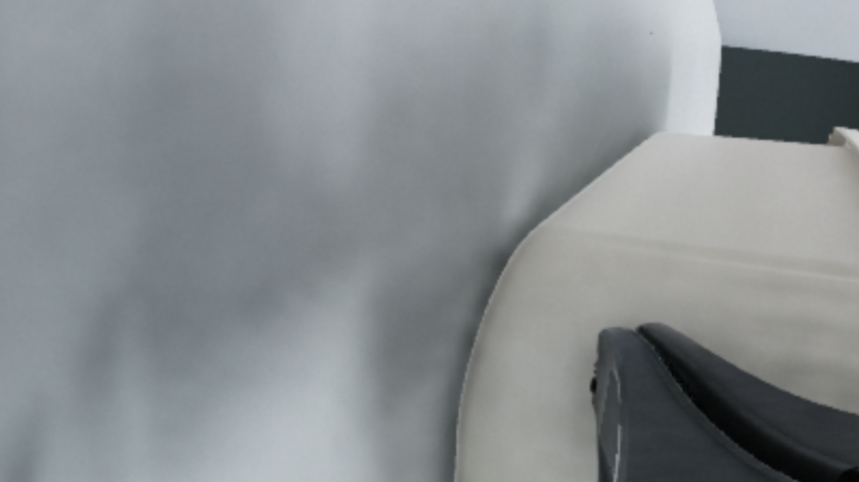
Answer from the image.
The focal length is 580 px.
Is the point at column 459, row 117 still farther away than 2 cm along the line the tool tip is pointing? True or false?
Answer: True.
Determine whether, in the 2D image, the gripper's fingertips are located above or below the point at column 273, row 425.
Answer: The gripper's fingertips appear above the point at column 273, row 425 in the 2D image.
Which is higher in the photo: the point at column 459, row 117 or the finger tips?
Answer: In the photo, the point at column 459, row 117 appears higher than the finger tips.
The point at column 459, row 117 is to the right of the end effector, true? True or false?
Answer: False.
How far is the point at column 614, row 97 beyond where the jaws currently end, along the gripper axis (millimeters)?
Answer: Still 165 mm.
